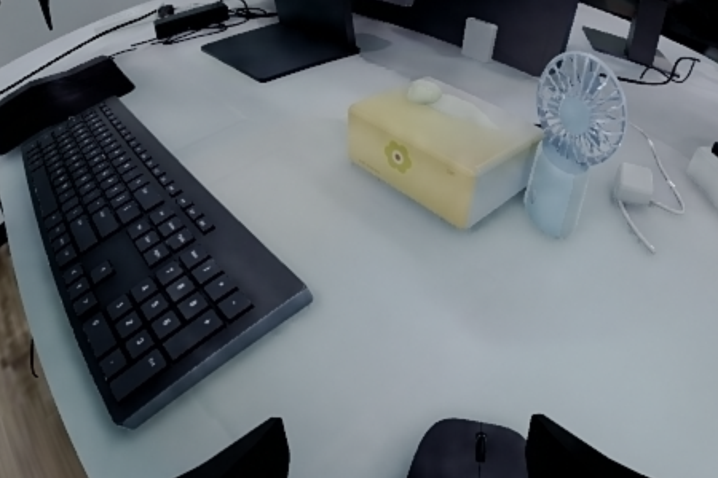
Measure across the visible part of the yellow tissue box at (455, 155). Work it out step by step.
True size ≈ 14.8 cm
Edges: (352, 104), (522, 189)
Apparent size = √((522 - 352)² + (189 - 104)²) = 190 px
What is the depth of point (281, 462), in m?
0.106
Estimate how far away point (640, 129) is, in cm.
46.2
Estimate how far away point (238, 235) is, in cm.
28.3
